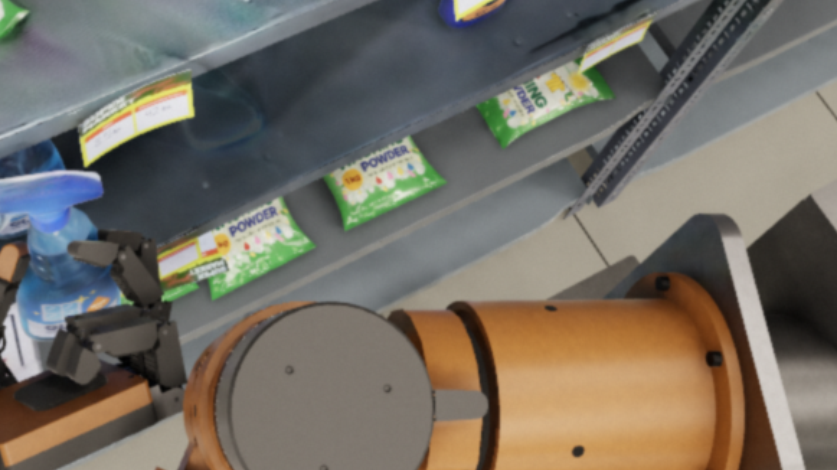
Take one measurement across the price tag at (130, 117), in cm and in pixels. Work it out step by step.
Physical size ≈ 10.2 cm
Opposite edges: (80, 141), (191, 90)
Size in the image = √((191 - 80)² + (141 - 90)²) = 122 px
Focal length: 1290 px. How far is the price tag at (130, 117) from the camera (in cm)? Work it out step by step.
Depth = focal length × physical size / size in the image = 1290 × 10.2 / 122 = 107.9 cm
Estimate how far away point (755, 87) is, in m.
2.48
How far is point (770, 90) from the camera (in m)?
2.48
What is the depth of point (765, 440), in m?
0.77
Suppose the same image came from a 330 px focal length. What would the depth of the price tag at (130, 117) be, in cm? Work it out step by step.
Depth = focal length × physical size / size in the image = 330 × 10.2 / 122 = 27.6 cm
